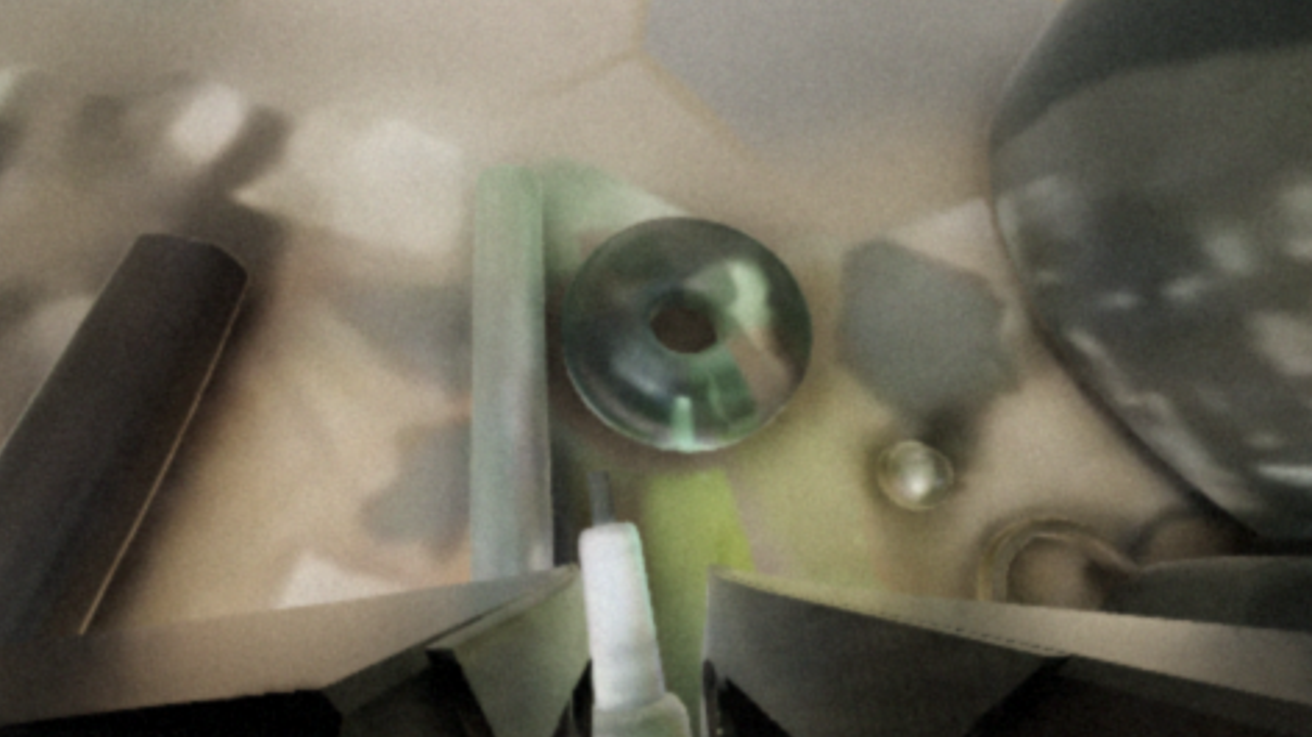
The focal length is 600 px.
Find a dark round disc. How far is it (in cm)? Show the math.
Pixel: (724, 257)
Edges: (562, 333), (813, 333)
Apparent size = 813 - 562 = 251 px
Real size ≈ 4.5 cm
Depth = focal length * real size / apparent size = 600 * 4.5 / 251 = 10.8 cm
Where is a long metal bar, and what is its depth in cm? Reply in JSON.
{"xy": [501, 501], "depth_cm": 9.2}
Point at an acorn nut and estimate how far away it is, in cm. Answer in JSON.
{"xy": [932, 482], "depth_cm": 9.7}
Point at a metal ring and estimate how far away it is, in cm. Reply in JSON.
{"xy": [996, 554], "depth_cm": 9.6}
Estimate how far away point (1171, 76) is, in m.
0.085
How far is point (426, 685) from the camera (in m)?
0.020
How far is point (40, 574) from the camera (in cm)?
8.4
